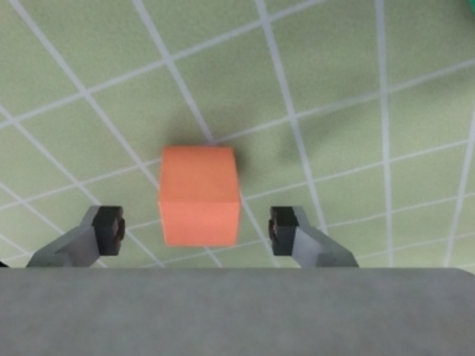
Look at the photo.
To grasp the orange block near (201, 183), the gripper must open about 1.4in.
As far as I can tell, the orange block near (201, 183) is 5.7in from the camera.
